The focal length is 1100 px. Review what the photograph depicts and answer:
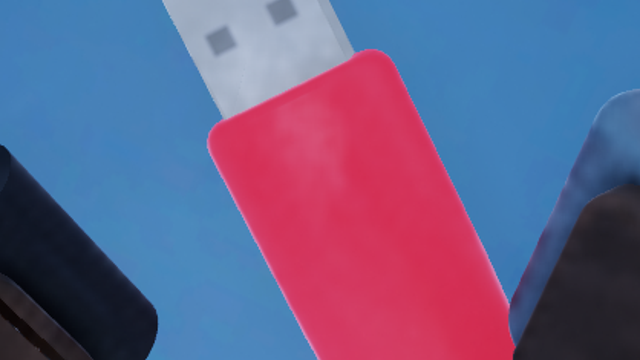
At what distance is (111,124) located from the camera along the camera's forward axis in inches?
4.03

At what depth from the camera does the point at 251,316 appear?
0.105 metres

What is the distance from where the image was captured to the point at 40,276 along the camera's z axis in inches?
3.17

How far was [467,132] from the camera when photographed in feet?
0.317

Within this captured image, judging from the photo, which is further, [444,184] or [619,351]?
[444,184]

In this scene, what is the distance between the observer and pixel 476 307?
92 millimetres

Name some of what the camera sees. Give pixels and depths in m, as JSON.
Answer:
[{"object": "red usb flash drive", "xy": [449, 346], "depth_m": 0.092}]

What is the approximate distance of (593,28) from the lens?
9.3 centimetres

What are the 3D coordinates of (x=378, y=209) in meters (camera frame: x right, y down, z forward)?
(0.005, 0.002, 0.090)

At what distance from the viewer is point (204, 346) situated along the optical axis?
0.106 meters

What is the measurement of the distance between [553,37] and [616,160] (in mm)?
25

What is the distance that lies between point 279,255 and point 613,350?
0.032m

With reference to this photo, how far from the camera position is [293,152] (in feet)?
0.295

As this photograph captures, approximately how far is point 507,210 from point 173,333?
34 millimetres

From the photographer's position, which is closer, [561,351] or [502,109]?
[561,351]

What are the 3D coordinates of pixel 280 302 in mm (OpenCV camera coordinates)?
(-4, 12, 104)

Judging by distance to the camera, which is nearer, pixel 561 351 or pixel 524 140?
pixel 561 351
